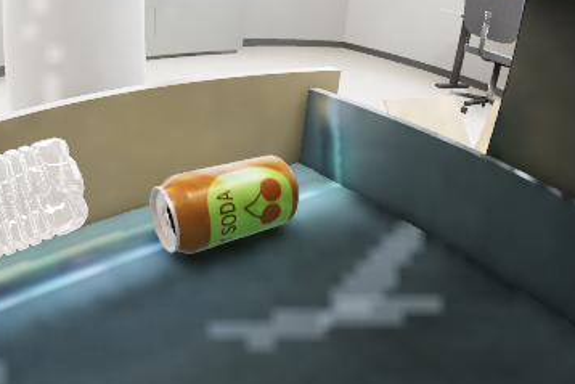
Is the orange soda can at column 217, row 217 small enough across to fit a 4 cm opening?
A. No
B. Yes
Answer:
A.
Length of the orange soda can at column 217, row 217?
A. 13 cm
B. 21 cm
Answer:
A.
How far away from the viewer does the orange soda can at column 217, row 217 sit?
A. 30 cm
B. 18 cm
Answer:
A.
